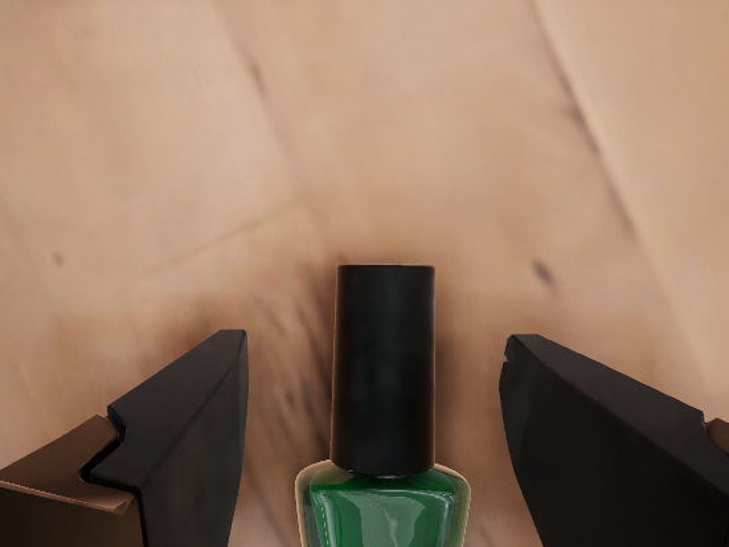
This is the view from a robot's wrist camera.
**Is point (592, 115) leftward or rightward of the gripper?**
For point (592, 115), it's right.

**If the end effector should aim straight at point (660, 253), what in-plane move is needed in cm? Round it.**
It needs 5 cm right and 1 cm up.

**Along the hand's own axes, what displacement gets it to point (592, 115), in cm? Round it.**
It's 4 cm right, 3 cm up and 2 cm forward.

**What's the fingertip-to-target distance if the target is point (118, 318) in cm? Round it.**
The fingertips are 4 cm from point (118, 318).

